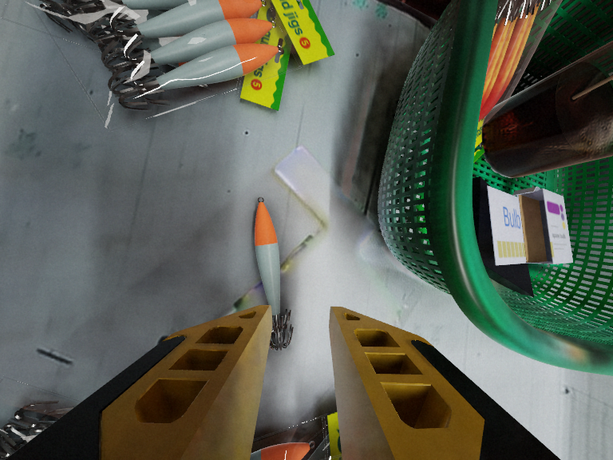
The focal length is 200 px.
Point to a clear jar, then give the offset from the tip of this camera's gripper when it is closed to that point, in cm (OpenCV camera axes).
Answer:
(552, 132), offset (20.4, -11.9, 7.5)

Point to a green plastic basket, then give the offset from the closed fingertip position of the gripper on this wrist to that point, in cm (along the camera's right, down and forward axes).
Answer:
(455, 159), offset (6.4, -6.8, -0.8)

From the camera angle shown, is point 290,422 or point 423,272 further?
point 290,422

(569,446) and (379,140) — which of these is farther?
(569,446)

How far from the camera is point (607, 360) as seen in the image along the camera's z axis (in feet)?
0.355

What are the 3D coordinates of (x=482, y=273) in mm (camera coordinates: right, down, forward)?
(74, 18, 85)

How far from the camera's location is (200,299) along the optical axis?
14.4 centimetres

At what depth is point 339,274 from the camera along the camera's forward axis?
0.569 ft

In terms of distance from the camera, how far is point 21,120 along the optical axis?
0.405ft

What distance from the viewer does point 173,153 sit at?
5.68 inches

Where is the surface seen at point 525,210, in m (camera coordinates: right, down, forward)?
(0.228, -0.020, 0.212)

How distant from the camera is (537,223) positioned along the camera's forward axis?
0.735 ft

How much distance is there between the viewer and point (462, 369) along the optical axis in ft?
0.667

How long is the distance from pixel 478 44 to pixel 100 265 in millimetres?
234

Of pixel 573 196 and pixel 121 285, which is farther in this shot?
pixel 573 196

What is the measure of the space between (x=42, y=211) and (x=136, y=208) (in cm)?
4.8

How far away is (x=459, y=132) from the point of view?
85mm

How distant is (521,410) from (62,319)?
420 millimetres

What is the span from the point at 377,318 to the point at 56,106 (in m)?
0.275
